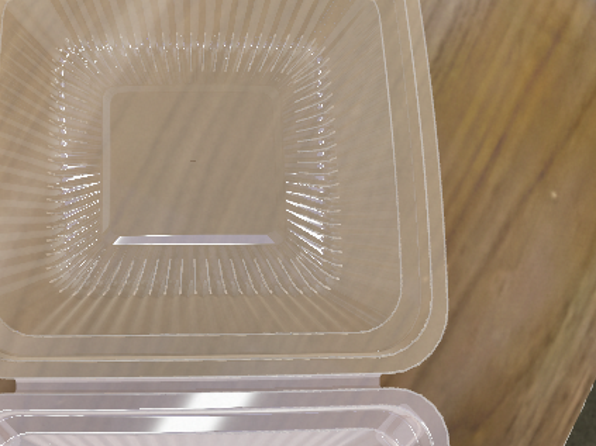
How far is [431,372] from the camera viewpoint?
0.23 metres

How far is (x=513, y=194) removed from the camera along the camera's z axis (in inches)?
9.73

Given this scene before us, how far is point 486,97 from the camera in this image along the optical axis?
25.2 cm

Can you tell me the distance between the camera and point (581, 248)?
250 mm

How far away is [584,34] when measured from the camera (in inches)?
10.54
